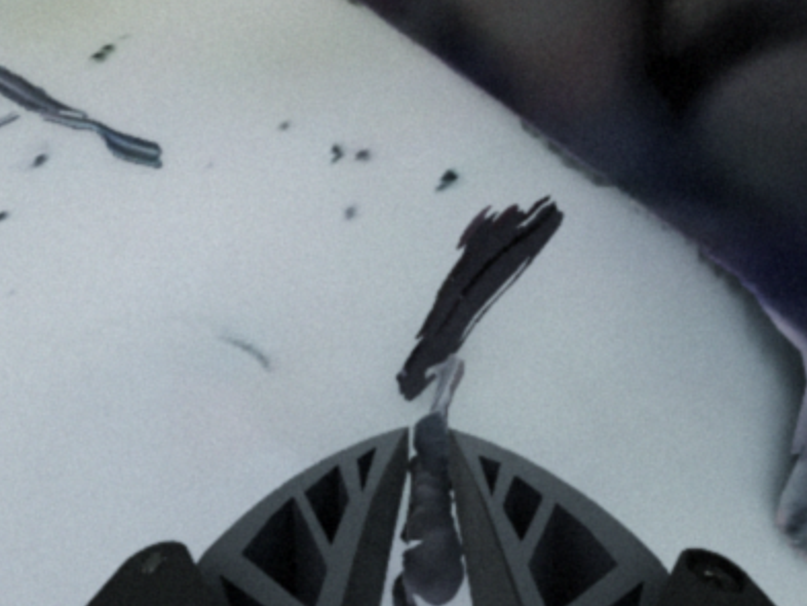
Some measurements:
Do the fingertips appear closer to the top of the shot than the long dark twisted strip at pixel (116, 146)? No
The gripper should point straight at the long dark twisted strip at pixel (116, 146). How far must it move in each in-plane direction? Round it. Left: 7 in and up: 4 in
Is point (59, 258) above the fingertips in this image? Yes
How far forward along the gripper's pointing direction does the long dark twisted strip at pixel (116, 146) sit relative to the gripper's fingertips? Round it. Approx. 6 in
